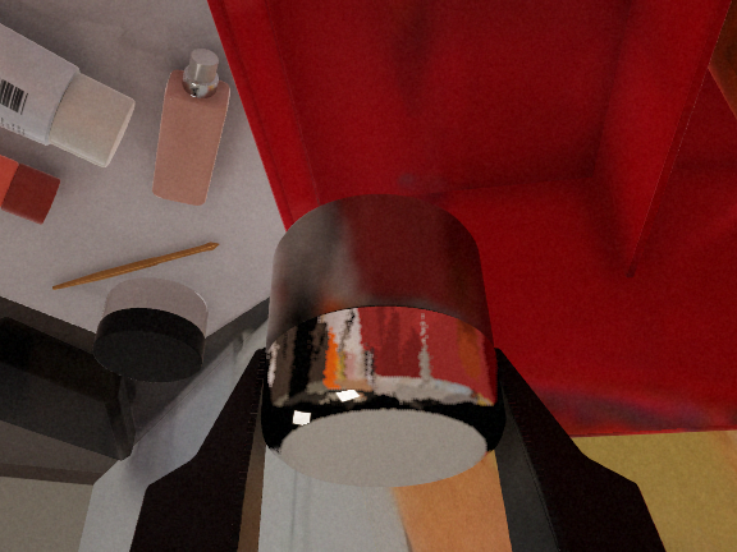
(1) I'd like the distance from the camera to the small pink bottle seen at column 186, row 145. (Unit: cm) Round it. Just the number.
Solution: 35
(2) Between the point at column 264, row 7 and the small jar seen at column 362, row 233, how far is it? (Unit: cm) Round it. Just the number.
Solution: 8
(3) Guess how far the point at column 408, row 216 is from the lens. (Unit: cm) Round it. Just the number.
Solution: 11
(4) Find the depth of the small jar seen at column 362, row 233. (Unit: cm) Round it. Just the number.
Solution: 10
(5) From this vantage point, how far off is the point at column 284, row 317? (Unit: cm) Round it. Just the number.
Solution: 10
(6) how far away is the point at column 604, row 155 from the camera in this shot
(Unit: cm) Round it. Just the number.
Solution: 19
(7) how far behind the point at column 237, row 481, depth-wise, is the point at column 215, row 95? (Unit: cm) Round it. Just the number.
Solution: 25
